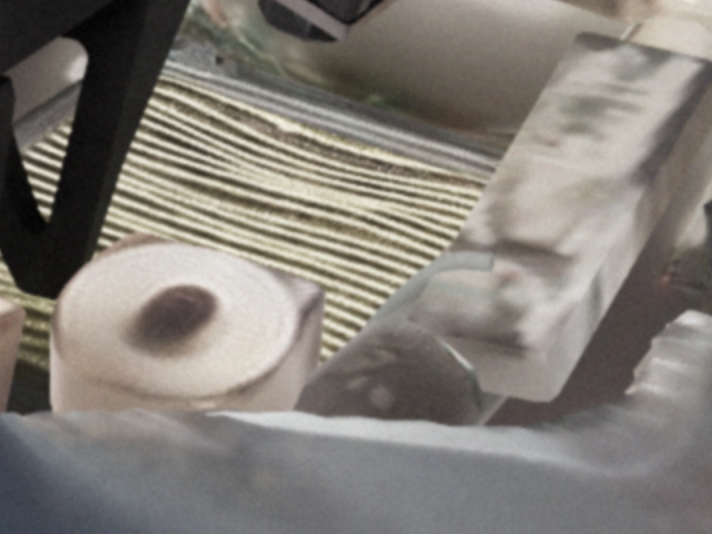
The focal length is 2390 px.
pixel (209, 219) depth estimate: 537 mm
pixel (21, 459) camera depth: 223 mm
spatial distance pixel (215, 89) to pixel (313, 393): 193 mm
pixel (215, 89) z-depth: 589 mm
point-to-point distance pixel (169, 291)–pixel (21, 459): 117 mm
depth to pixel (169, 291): 339 mm
